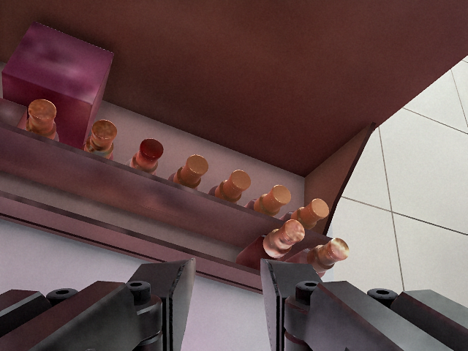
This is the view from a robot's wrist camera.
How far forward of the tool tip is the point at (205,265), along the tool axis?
About 9.5cm.
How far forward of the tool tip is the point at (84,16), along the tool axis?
About 8.8cm.
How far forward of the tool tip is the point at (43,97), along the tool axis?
About 7.6cm.
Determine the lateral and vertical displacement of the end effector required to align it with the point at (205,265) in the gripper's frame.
1.4cm to the left / 2.6cm down.
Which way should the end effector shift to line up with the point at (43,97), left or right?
Left.
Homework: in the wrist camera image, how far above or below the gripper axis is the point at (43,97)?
6.6cm up.
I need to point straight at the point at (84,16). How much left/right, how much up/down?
7.8cm to the left / 11.1cm up.
